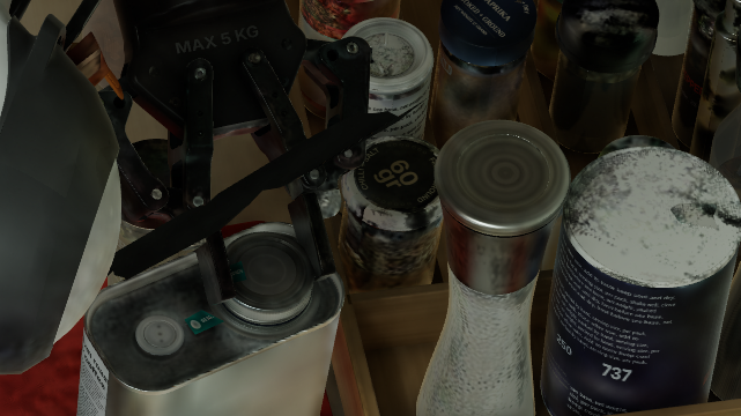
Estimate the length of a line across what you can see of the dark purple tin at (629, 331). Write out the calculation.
Real span ≈ 8.4 cm
Edge pixels: (546, 316), (717, 347)
Apparent span = √((717 - 546)² + (347 - 316)²) = 174 px
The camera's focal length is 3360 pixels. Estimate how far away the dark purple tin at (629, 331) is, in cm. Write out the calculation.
Depth = focal length · real span / apparent span = 3360 · 8.4 / 174 = 162.2 cm
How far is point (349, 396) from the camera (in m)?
1.693
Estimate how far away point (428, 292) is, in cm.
170.0
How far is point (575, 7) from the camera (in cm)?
174.4
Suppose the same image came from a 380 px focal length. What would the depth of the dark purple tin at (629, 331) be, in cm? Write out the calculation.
Depth = focal length · real span / apparent span = 380 · 8.4 / 174 = 18.3 cm
